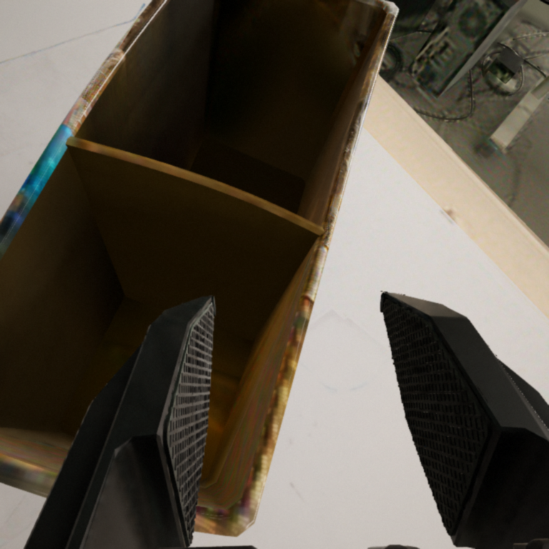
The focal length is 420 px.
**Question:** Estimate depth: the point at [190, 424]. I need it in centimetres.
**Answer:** Close to 7.0 cm.

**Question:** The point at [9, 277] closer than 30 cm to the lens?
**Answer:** Yep

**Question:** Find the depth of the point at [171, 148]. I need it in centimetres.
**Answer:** The camera is 26.7 cm from the point at [171, 148].

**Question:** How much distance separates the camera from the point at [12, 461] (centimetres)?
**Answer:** 10.7 cm, roughly.

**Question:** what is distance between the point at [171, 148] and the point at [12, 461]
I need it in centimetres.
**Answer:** Roughly 20.6 cm in a straight line.

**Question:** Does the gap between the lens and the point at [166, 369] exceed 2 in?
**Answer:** Yep

